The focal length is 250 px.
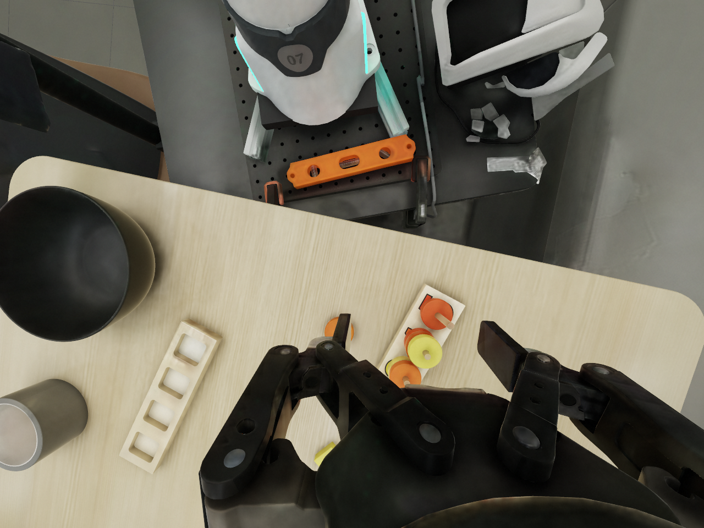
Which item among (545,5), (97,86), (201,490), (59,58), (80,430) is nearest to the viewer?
(201,490)

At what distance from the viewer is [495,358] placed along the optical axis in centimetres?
13.3

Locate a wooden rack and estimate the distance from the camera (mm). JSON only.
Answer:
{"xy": [181, 363], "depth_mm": 323}

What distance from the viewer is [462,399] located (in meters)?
0.086

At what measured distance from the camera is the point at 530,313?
305 millimetres

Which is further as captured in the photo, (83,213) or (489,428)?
(83,213)

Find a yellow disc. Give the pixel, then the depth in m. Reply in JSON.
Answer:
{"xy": [418, 342], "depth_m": 0.271}

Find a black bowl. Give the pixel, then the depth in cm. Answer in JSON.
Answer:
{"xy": [94, 280], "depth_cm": 33.4}

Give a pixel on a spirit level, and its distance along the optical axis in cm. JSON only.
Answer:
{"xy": [394, 146], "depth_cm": 36.7}

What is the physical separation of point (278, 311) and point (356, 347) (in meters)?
0.113

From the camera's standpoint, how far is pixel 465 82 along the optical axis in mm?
370

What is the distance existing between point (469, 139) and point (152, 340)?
54.0cm

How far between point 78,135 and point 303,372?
713 mm

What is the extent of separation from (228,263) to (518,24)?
18.85 inches

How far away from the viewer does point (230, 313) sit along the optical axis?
329 millimetres

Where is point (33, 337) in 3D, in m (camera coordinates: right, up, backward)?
(-0.449, -0.104, -0.349)

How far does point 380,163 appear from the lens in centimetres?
37.1

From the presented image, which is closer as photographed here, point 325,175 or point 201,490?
point 201,490

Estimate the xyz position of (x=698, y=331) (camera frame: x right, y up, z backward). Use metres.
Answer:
(0.412, -0.081, -0.294)

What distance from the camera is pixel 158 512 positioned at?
0.357 m

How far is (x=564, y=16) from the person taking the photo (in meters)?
0.296
